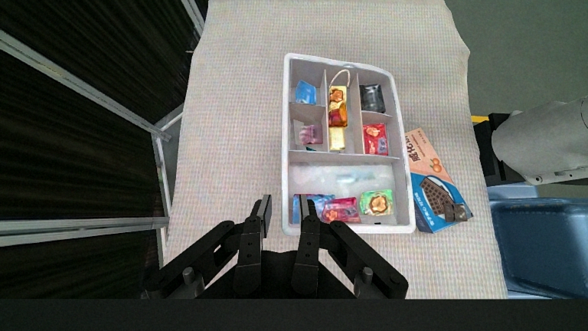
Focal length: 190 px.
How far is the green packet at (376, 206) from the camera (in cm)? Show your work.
Actual size ≈ 4.0 cm
Edges: (360, 206), (393, 206)
Size in the image = 393 - 360 = 33 px
Depth = focal length × actual size / size in the image = 190 × 4.0 / 33 = 23.0 cm
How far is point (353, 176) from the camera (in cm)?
25.9
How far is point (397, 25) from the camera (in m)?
0.559
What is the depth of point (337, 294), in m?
0.092
